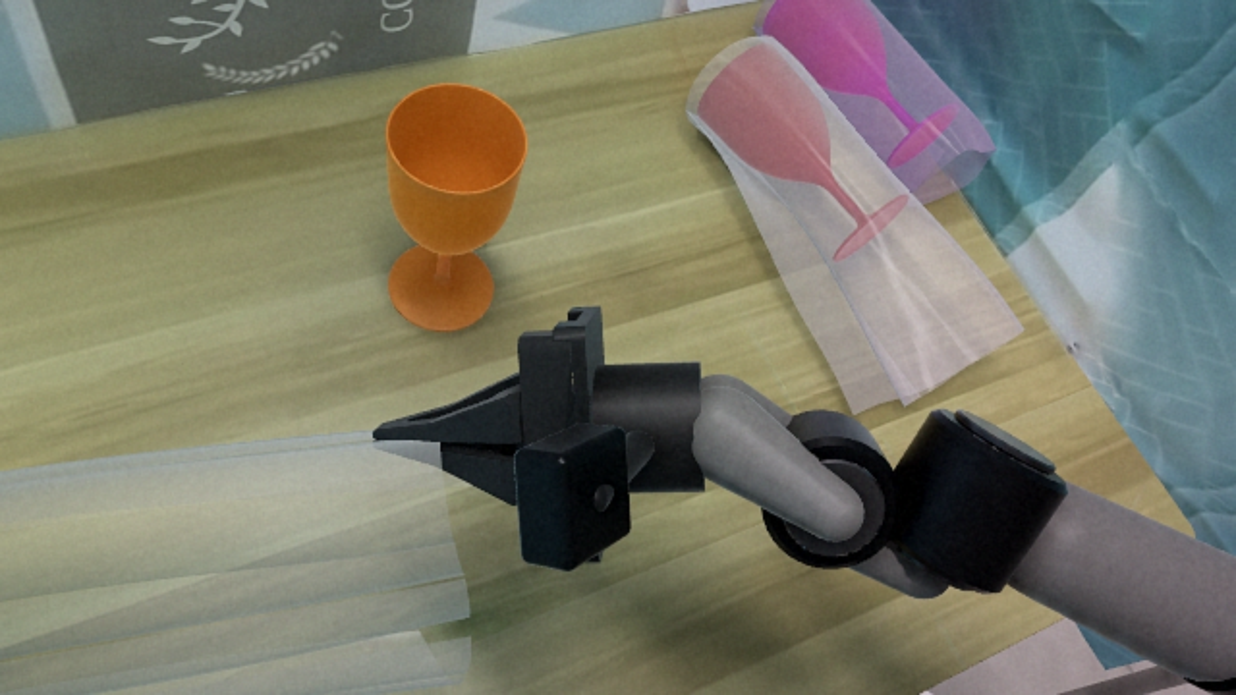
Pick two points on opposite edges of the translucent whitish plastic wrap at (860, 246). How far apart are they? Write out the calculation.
Real size ≈ 30.8 cm
Endpoints: (733, 44), (945, 382)
Apparent size = √((945 − 733)² + (382 − 44)²) = 399 px
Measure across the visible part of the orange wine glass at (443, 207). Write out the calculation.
Real size ≈ 7.2 cm
Endpoints: (392, 207), (511, 207)
Apparent size = 511 − 392 = 119 px
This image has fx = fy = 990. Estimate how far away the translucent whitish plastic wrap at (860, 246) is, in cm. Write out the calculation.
Distance = focal length × real size / apparent size = 990 × 30.8 / 399 = 76.4 cm
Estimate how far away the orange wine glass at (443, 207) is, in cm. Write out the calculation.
Distance = focal length × real size / apparent size = 990 × 7.2 / 119 = 59.9 cm
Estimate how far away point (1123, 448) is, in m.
0.786
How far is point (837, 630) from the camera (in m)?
0.665
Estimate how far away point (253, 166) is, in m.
0.739
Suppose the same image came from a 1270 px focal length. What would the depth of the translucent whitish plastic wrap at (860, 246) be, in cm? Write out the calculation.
Distance = focal length × real size / apparent size = 1270 × 30.8 / 399 = 98.0 cm
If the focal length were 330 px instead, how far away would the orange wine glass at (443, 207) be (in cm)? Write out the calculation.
Distance = focal length × real size / apparent size = 330 × 7.2 / 119 = 20.0 cm
